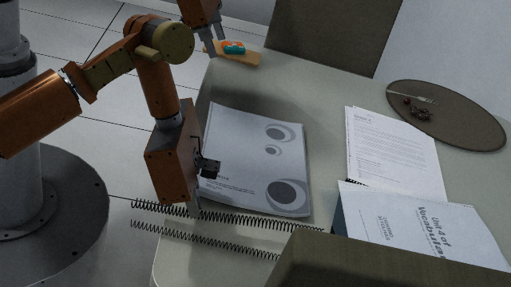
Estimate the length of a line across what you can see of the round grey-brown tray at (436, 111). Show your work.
Actual size: about 34.1 cm
Opposite edges: (387, 86), (504, 145)
Apparent size = sqrt((504 - 387)^2 + (145 - 86)^2) = 131 px
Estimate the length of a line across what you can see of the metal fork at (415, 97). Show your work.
Actual size: about 15.4 cm
Opposite edges: (385, 90), (437, 103)
Apparent size = sqrt((437 - 385)^2 + (103 - 90)^2) = 54 px
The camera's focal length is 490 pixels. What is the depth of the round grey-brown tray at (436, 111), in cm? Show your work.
Depth = focal length * actual size / apparent size = 490 * 34.1 / 131 = 127.5 cm
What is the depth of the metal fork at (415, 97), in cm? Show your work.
Depth = focal length * actual size / apparent size = 490 * 15.4 / 54 = 139.7 cm
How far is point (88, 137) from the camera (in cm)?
204.5
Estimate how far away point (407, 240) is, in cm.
86.1
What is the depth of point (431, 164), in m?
1.099
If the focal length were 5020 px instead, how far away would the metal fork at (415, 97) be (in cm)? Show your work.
Depth = focal length * actual size / apparent size = 5020 * 15.4 / 54 = 1431.6 cm
